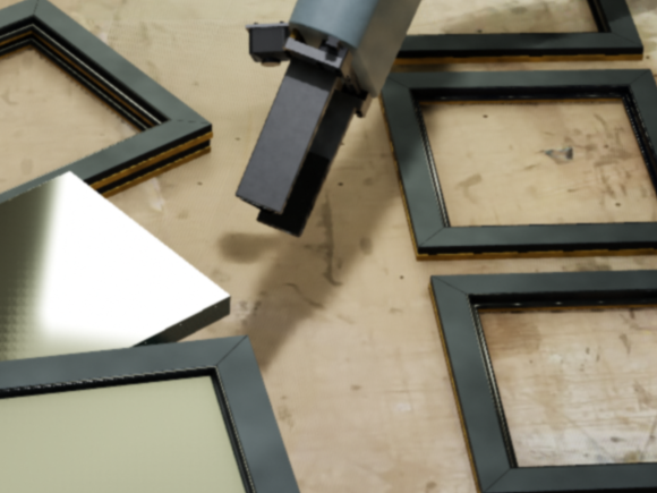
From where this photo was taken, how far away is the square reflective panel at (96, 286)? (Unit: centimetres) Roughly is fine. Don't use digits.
One hundred fifty centimetres.
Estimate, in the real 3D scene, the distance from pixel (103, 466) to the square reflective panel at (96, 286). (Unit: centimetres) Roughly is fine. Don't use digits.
Thirty-four centimetres.
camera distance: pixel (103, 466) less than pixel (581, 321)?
Yes.
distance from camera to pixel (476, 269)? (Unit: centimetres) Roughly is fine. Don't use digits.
One hundred sixty-eight centimetres.
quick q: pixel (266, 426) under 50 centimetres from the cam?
No.
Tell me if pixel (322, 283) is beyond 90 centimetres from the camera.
Yes.
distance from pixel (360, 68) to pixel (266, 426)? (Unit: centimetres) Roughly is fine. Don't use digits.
Thirty-six centimetres.
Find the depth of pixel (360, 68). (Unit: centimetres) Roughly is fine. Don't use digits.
One hundred fifty centimetres.
